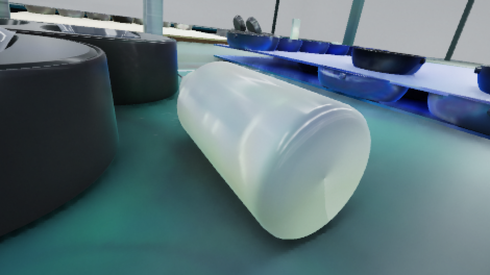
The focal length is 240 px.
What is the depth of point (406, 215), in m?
0.085
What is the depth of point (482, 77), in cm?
21.2
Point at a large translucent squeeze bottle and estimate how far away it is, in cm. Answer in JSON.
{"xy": [321, 138], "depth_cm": 5.5}
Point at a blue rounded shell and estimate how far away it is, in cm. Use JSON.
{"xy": [380, 92], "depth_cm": 22.9}
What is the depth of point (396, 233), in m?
0.076
